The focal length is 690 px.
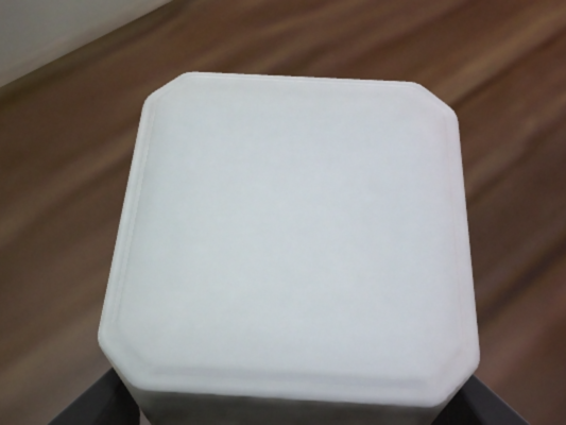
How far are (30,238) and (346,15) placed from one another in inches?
5.43

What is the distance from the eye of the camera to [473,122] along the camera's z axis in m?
0.230

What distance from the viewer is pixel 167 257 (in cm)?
9.1

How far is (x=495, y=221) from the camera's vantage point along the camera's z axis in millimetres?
210

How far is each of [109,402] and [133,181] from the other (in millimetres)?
31

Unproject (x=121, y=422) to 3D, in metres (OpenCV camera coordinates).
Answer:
(-0.024, 0.032, 0.103)

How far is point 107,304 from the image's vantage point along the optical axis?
9.0 centimetres

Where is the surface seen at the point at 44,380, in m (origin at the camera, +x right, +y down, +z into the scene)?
(-0.063, 0.045, 0.181)

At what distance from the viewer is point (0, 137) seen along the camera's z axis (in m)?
0.223

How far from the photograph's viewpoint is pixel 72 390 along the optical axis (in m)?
0.180

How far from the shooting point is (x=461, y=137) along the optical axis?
0.743ft

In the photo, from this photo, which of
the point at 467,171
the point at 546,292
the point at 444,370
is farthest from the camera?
the point at 467,171

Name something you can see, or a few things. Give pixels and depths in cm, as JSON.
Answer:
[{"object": "white ring box", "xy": [332, 199], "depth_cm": 9.5}]

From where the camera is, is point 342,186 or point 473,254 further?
point 473,254

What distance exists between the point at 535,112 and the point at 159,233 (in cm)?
17.7

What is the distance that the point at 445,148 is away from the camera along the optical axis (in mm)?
101

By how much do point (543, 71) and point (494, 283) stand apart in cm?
8.8
